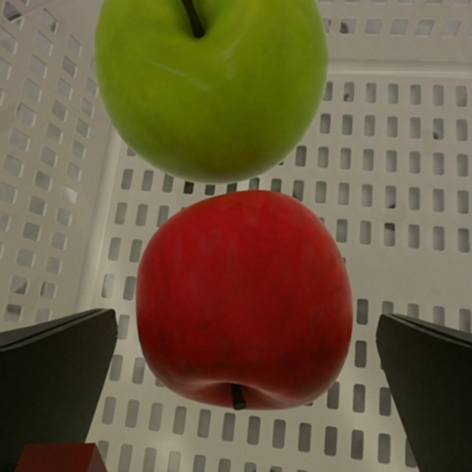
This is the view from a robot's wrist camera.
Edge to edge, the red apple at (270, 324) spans 6.0cm.
